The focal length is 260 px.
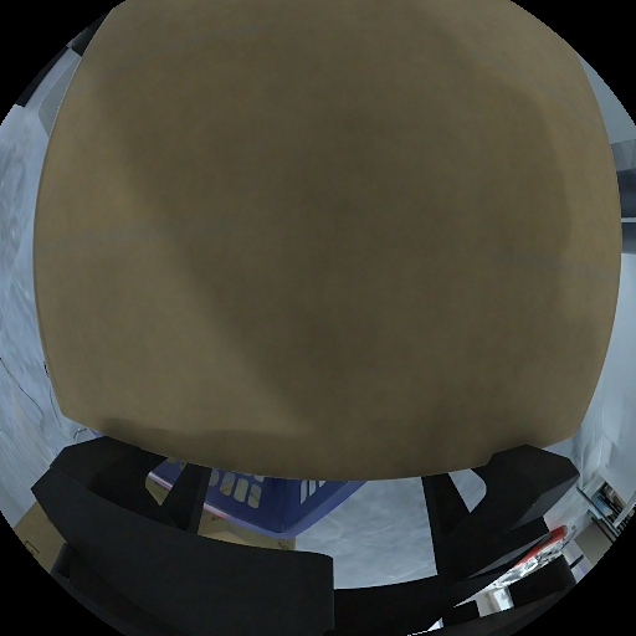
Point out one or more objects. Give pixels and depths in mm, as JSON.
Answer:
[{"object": "large brown cardboard parcel", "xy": [390, 254], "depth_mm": 40}]

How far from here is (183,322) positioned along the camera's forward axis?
1.67 inches

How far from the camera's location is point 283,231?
39mm

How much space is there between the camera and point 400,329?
4.3 cm

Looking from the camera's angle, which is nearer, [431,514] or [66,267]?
[66,267]

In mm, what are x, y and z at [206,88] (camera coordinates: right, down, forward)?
(-21, -44, 32)

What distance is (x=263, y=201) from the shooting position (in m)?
0.038

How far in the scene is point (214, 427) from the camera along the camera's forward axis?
1.88 inches

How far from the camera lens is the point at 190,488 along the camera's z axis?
3.02 inches

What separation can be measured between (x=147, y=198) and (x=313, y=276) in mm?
35

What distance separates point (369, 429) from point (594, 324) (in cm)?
7.2

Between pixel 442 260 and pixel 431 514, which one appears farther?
pixel 431 514

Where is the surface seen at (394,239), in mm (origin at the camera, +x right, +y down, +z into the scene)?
(12, -13, 39)

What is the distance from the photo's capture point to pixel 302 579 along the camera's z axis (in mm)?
24

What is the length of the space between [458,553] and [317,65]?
0.135m

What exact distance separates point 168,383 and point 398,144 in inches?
2.46

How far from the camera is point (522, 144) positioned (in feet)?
0.109
